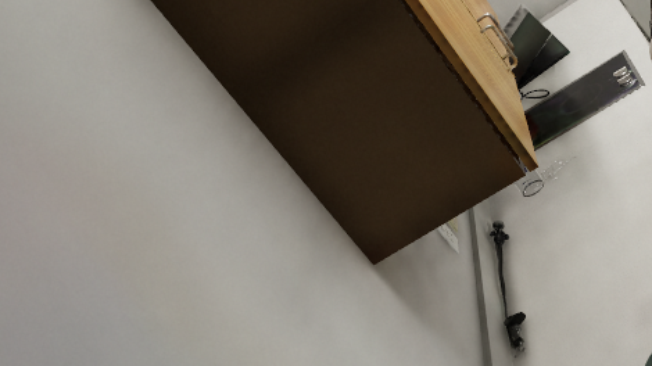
Q: Range to pixel x=138, y=246, in cm? Just the number.
A: 109
Q: Using depth, how far is pixel x=56, y=114 from pixel x=138, y=246, in cm? Just the number.
A: 19
Q: Where along the depth axis is pixel x=502, y=114, counting from the camera, in cm? Just the number.
A: 155
Q: Give the depth of pixel x=106, y=39 relative to the camera. (Unit: cm) Just the number.
A: 131
